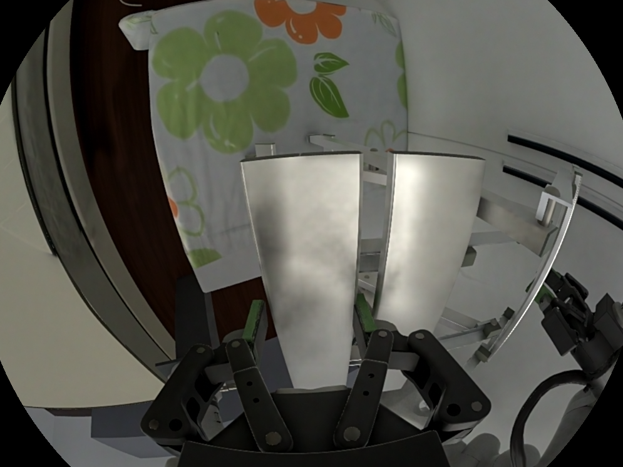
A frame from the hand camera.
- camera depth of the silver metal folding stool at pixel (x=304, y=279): 13 centimeters
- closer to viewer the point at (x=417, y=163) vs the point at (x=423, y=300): the point at (x=417, y=163)
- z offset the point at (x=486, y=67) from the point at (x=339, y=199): 17 centimeters
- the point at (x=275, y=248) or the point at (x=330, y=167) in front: the point at (x=330, y=167)
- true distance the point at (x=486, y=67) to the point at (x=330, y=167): 48 centimeters
